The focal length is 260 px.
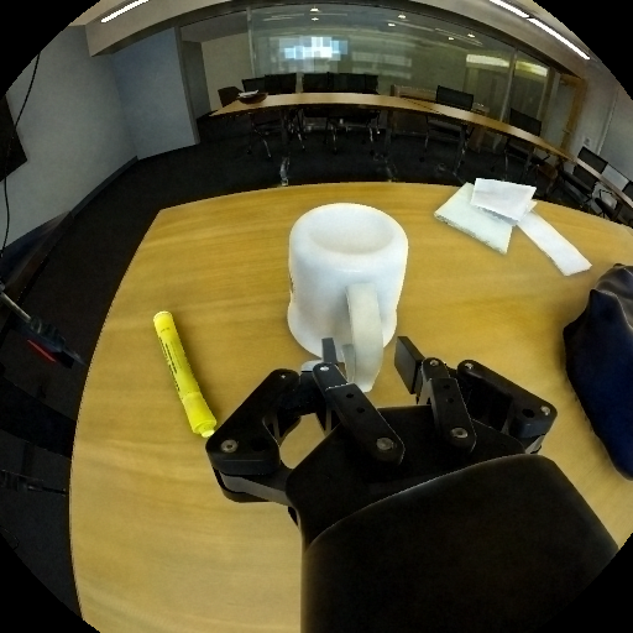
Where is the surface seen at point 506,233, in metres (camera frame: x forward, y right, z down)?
(0.307, 0.281, -0.124)

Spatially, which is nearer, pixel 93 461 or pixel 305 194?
pixel 93 461

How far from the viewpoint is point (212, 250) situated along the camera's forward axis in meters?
0.293

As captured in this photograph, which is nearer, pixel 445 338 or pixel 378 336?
pixel 378 336

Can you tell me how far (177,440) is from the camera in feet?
0.530

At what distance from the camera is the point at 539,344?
202 mm

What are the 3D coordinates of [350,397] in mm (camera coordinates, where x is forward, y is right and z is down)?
(95, 13, 30)

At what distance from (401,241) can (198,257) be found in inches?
9.25

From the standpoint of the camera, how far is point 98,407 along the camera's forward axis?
0.562 feet

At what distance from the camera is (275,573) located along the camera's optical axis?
0.354ft

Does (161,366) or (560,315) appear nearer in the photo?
(161,366)

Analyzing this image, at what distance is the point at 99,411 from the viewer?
169 mm

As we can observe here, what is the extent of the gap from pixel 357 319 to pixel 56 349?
388mm

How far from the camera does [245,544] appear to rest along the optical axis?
12.0 cm

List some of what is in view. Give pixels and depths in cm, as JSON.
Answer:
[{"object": "paper towel", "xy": [497, 194], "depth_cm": 34.2}, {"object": "yellow cylinder", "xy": [166, 341], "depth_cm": 19.4}, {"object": "white cup", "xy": [356, 307], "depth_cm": 14.2}]

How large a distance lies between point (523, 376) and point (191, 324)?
0.311 m

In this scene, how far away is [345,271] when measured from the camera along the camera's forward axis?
14.0cm

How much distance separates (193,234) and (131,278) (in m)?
0.102
